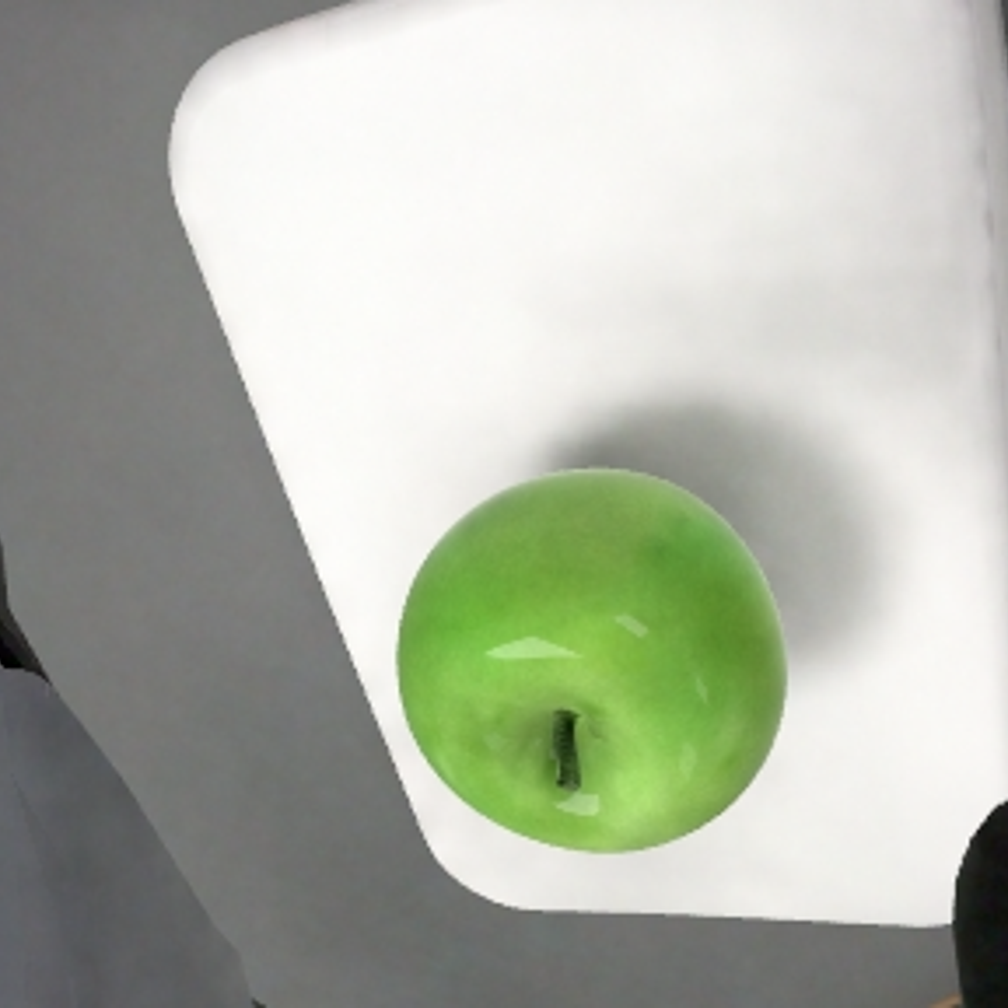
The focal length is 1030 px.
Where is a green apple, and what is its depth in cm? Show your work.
Pixel: (537, 642)
Opposite edges: (396, 661), (787, 661)
Span in pixels = 787 - 396 = 391 px
True span ≈ 7.7 cm
Depth = focal length × true span / span in pixels = 1030 × 7.7 / 391 = 20.3 cm
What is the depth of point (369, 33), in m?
0.214
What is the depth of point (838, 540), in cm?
23.9
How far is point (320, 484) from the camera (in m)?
0.271
